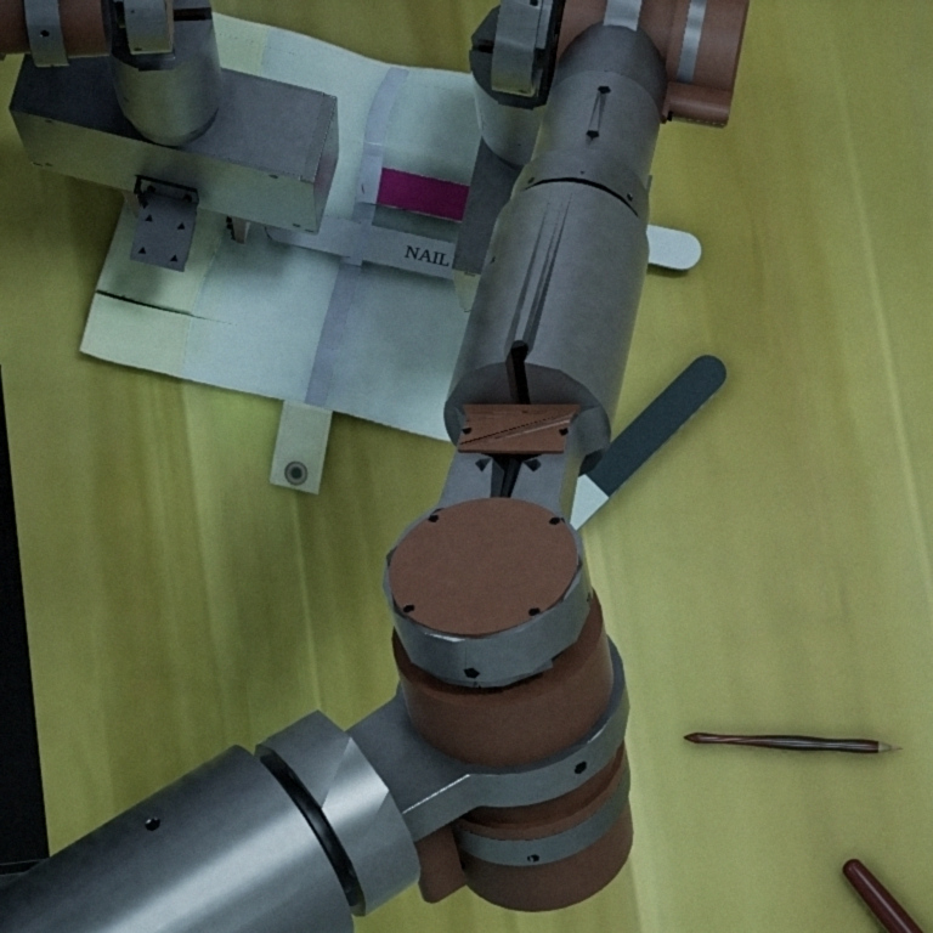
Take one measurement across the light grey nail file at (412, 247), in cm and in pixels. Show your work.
Actual span ≈ 2.0 cm
Edge pixels: (407, 272), (416, 234)
Span in pixels = √((416 - 407)² + (272 - 234)²) = 39 px
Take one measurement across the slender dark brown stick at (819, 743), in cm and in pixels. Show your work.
Actual span ≈ 10.9 cm
Edge pixels: (684, 737), (901, 747)
Span in pixels = √((901 - 684)² + (747 - 737)²) = 217 px
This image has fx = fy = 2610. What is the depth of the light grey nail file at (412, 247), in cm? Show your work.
Depth = focal length × actual span / span in pixels = 2610 × 2.0 / 39 = 133.8 cm
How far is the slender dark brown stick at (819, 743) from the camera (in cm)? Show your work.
Depth = focal length × actual span / span in pixels = 2610 × 10.9 / 217 = 131.1 cm
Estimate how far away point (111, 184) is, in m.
1.27
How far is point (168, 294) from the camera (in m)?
1.33
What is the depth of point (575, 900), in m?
0.90
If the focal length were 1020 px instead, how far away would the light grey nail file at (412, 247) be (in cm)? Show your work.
Depth = focal length × actual span / span in pixels = 1020 × 2.0 / 39 = 52.3 cm
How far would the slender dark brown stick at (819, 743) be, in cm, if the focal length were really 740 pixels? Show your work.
Depth = focal length × actual span / span in pixels = 740 × 10.9 / 217 = 37.2 cm
